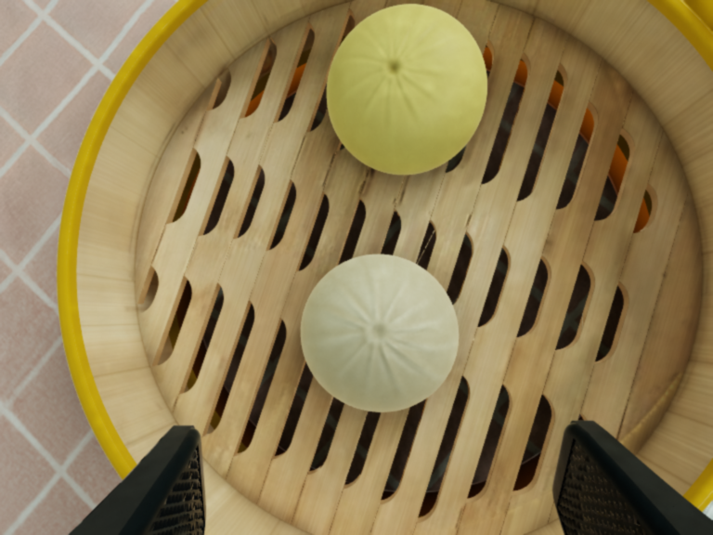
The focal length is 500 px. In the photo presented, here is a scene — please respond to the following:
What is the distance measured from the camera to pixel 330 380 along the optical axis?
15.6cm

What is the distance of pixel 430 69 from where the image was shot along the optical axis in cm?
15.3

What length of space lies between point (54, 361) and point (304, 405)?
122 mm

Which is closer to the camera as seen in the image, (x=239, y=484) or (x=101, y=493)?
(x=239, y=484)

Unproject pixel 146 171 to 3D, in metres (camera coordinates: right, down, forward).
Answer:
(-0.081, -0.037, 0.194)

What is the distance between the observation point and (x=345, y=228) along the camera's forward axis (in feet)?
0.62

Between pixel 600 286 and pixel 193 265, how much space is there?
15.1 cm

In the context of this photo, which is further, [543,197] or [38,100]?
[38,100]

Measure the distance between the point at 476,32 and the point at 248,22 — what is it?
0.09 meters

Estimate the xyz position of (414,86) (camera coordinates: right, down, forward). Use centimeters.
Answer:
(1.8, -5.5, 15.4)

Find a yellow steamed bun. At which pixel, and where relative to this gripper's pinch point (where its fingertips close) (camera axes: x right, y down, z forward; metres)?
(403, 75), offset (0.009, -0.096, 0.055)

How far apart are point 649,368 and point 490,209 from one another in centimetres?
7.8

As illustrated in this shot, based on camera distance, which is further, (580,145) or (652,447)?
(580,145)

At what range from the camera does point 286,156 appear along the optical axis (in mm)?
196

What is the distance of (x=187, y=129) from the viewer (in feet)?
0.66

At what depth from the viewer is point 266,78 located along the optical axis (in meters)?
0.22

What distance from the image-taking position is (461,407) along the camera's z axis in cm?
20.5

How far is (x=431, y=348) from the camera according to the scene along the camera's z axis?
0.487ft
